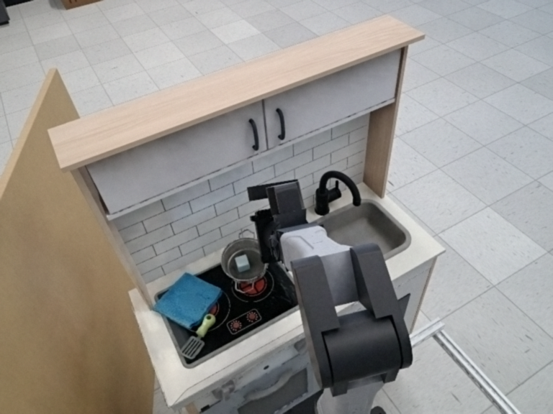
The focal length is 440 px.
* **direct distance the spot at pixel <479, 215>–the spot at pixel <381, 144> (cm):** 114.3
* **viewer distance to the slotted spatula located at <209, 323> (cm):** 87.2
* **the spot at pixel <491, 218> rearward offset from the spot at pixel <168, 339> (cm):** 103.6
* **nearer of the blue folded cloth located at <189, 288> and the spot at pixel <160, 407>:** blue folded cloth located at <189, 288>
* **viewer distance to the spot at pixel <443, 205> (cm):** 198.4
* **the metal pot located at <246, 247> distance from the blue folded cloth located at <189, 288> (cm):** 15.1
